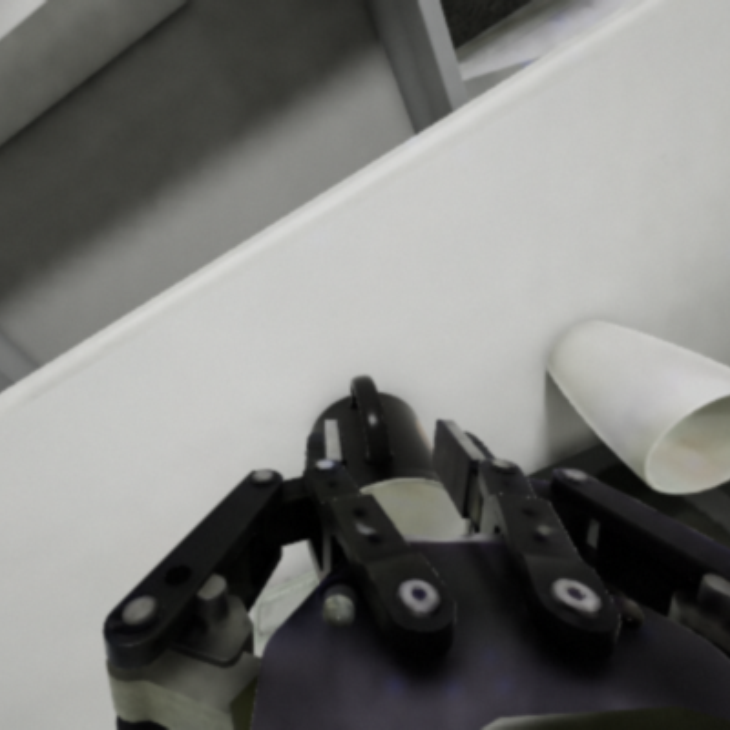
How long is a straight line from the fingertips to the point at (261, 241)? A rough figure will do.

14 centimeters from the fingertips.

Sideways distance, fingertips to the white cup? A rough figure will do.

My estimate is 15 centimeters to the right.

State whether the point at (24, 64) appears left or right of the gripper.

Left, I think.

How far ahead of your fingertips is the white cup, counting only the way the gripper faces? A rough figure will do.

3 centimeters ahead.

